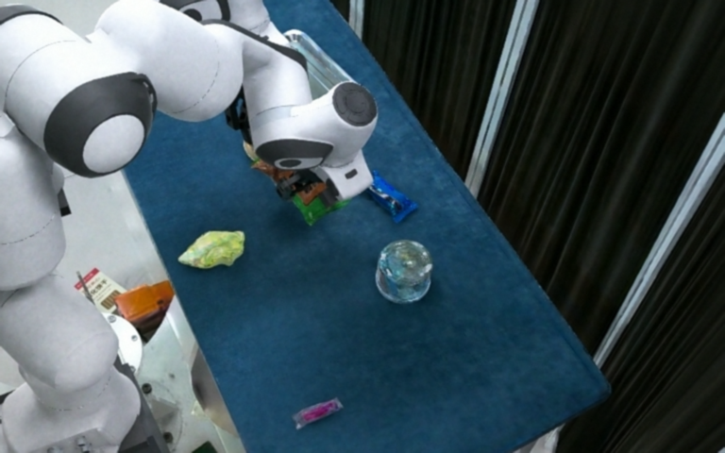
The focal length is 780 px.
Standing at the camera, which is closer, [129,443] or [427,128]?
[129,443]

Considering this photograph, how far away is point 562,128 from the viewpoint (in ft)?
4.74

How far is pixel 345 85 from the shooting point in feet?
3.61

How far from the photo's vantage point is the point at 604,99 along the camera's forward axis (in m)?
1.31

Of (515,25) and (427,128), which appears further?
(427,128)

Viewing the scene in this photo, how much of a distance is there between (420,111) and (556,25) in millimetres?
568

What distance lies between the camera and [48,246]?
33.67 inches

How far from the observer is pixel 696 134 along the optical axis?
3.731ft

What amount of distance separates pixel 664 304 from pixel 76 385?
33.70 inches

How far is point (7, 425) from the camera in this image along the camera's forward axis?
1.17 meters

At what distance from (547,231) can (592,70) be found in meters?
0.41

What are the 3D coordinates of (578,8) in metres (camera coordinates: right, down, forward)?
(0.355, -0.360, 1.291)

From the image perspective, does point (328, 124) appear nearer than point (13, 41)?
No

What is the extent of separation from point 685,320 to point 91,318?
776 mm

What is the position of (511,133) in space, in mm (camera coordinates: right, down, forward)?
(305, -190, 1606)

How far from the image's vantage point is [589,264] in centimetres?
152.8

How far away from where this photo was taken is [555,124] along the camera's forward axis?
1459mm
